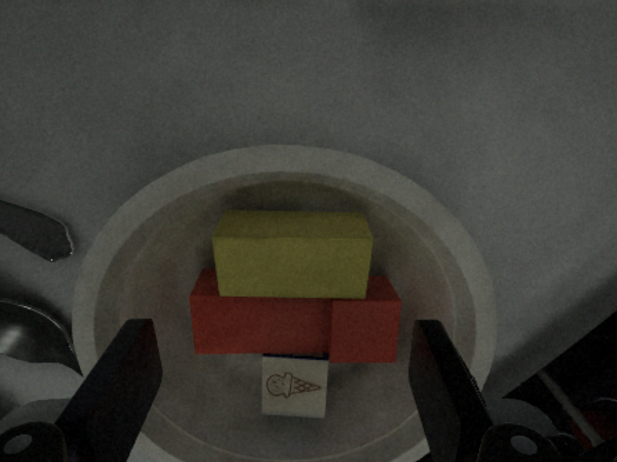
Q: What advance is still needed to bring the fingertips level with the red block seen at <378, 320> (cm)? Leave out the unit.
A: 4.6
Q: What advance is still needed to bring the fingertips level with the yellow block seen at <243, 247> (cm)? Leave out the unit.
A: 4.3
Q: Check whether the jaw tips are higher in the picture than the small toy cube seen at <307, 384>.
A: yes
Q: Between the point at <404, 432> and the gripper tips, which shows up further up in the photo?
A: the gripper tips
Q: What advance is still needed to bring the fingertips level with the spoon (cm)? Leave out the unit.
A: 7.7
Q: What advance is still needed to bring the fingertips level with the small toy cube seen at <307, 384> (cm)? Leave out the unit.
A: 4.4
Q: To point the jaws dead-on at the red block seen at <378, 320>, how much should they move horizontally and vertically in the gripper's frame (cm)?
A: right 3.5, then down 2.5
